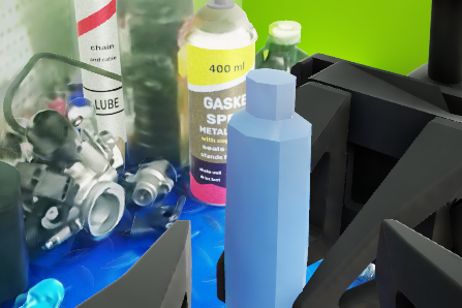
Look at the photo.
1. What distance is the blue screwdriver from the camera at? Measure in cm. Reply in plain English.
I'd estimate 14.6 centimeters.
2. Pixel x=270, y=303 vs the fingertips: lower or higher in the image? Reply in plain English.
In the image, pixel x=270, y=303 appears lower than the fingertips.
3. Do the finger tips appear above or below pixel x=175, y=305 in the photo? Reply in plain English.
In the photo, the finger tips are above pixel x=175, y=305.
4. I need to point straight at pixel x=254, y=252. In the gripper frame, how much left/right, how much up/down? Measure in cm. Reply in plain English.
The sideways and vertical offset from the gripper's axis to pixel x=254, y=252 is 0.5 centimeters to the left and 1.9 centimeters down.
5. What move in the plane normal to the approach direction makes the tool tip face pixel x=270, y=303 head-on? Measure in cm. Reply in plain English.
Translate 0.0 centimeters to the left and 3.5 centimeters down.
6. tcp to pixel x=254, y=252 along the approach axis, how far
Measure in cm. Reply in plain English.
2.2 centimeters forward.
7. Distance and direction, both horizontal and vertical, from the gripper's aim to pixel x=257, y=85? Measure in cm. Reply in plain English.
0.5 centimeters to the left and 2.4 centimeters up in the gripper's own frame.
